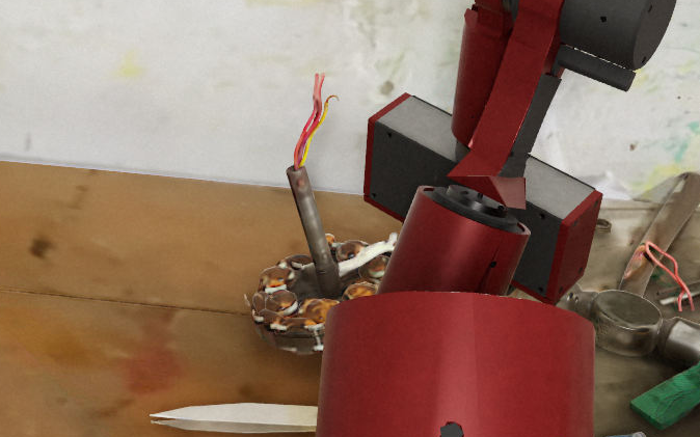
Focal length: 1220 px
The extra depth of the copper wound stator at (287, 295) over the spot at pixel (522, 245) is 284 millimeters.
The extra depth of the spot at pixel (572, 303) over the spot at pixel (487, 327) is 689 millimeters.
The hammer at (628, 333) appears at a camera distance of 998 millimeters.
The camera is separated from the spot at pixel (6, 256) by 1091 millimeters.
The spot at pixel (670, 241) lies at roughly 1117 millimeters from the camera.
